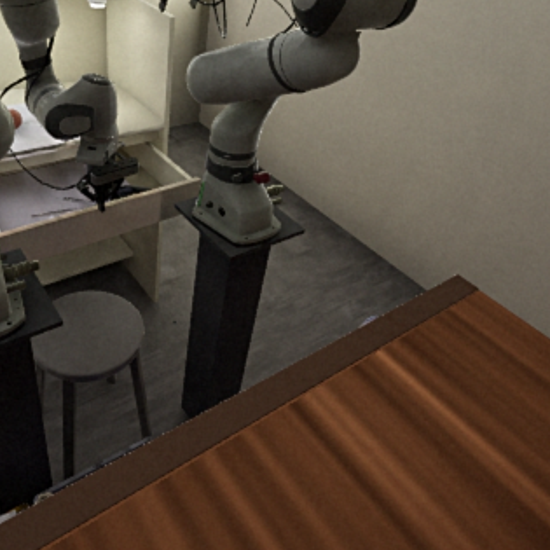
<question>What's the depth to the stool at x=95, y=343? Answer in a sentence.</question>
<answer>The distance from the camera to the stool at x=95, y=343 comes out to 1.34 metres.</answer>
<question>Camera-to-point at x=49, y=177 range? Answer in a sentence.</question>
<answer>The range from the camera to the point at x=49, y=177 is 1.57 metres.</answer>
<question>Say the depth of the point at x=100, y=285. Answer in a sentence.</question>
<answer>The distance between the lens and the point at x=100, y=285 is 2.14 metres.</answer>
<question>Could you estimate how far the point at x=271, y=458 is from the camera? Answer in a sentence.</question>
<answer>From the viewpoint of this photo, the point at x=271, y=458 is 0.61 metres away.</answer>
<question>If you measured straight from the stool at x=95, y=343 to the point at x=271, y=458 with a ruler, what would you get? Answer in a sentence.</question>
<answer>From the stool at x=95, y=343 to the point at x=271, y=458 it is 0.87 metres.</answer>
<question>How far into the scene is the point at x=416, y=184, counting from the camera? Answer in a sentence.</question>
<answer>By my estimate, the point at x=416, y=184 is 2.36 metres from the camera.</answer>
